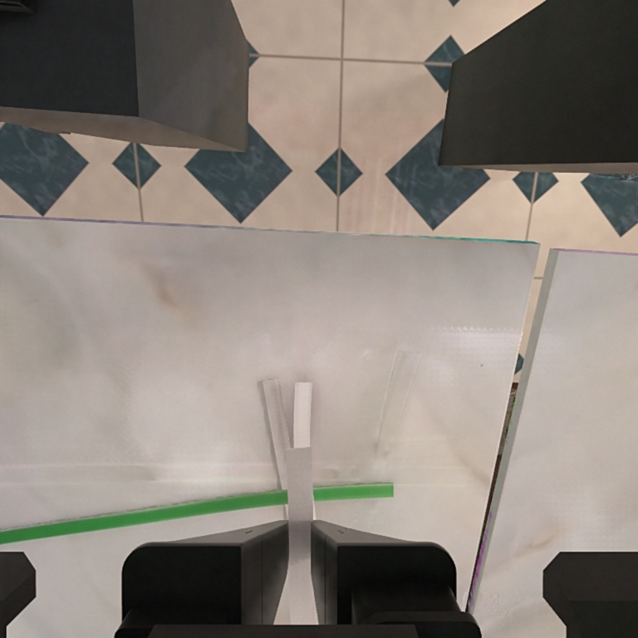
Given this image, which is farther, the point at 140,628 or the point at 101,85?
the point at 101,85

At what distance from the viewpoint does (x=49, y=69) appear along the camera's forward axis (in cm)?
20.3

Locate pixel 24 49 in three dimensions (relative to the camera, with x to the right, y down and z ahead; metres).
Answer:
(-0.130, -0.119, 0.200)

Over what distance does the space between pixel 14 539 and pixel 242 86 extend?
0.546m

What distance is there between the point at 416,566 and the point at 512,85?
49.3 cm

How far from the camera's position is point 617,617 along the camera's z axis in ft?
0.280

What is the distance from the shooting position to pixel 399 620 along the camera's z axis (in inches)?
3.60

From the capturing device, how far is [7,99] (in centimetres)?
20.6

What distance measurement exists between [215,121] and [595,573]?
0.415m

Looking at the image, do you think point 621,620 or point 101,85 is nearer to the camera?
point 621,620

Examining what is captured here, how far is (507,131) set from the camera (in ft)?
1.538

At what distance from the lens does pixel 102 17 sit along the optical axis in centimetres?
19.7

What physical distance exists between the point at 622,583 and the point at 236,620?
0.086 metres

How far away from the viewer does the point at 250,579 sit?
11.7cm

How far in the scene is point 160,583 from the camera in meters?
0.110

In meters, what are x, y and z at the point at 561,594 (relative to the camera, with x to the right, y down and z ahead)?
(0.048, 0.055, 0.090)

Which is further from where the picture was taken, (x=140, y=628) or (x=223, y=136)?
(x=223, y=136)
